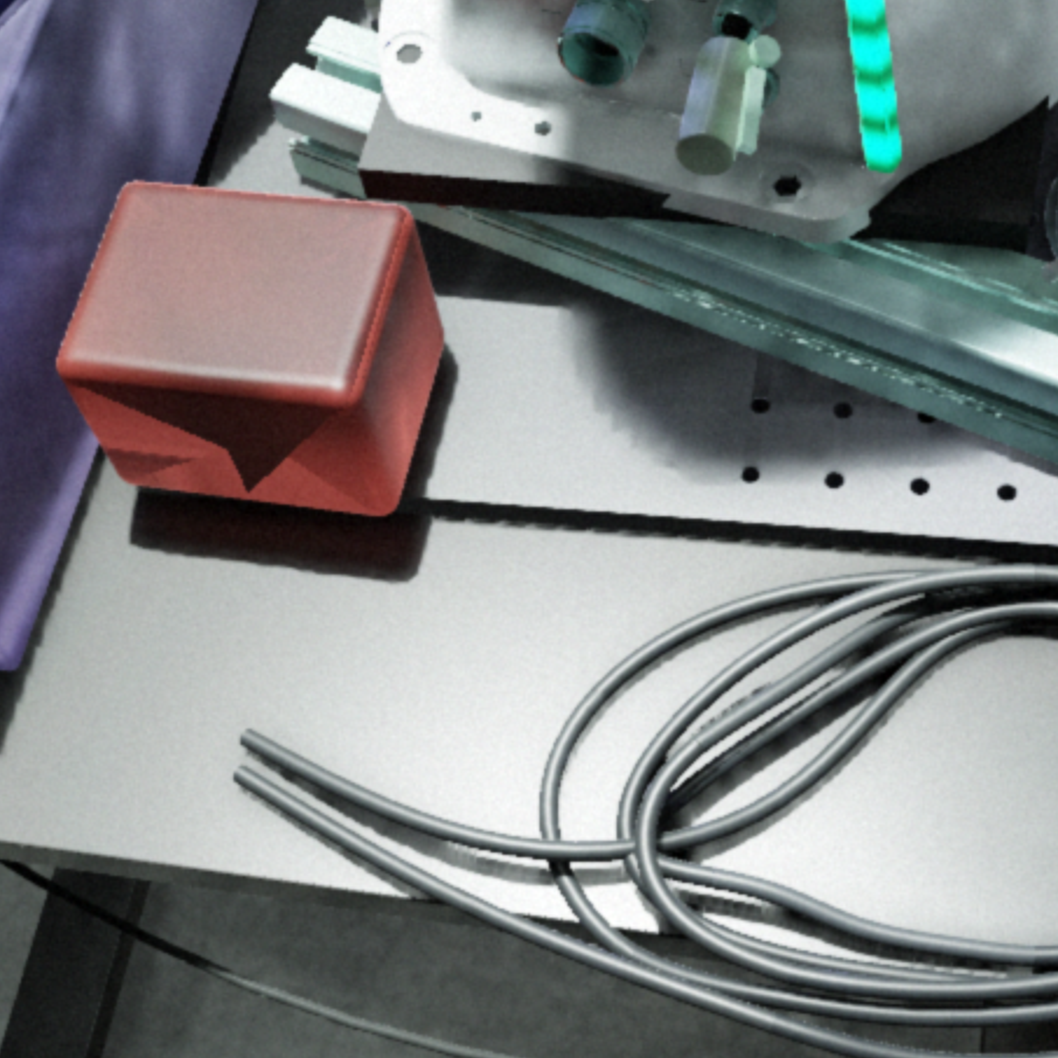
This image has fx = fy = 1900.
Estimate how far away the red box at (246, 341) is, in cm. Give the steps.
Actual span ~ 11.3 cm
Edges: (72, 320), (437, 366)
Span in the image = sqrt((437 - 72)**2 + (366 - 320)**2) = 368 px
Depth = focal length * actual span / span in the image = 1900 * 11.3 / 368 = 58.3 cm
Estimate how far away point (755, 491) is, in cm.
58.0
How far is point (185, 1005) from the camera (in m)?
1.522
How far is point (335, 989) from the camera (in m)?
1.507
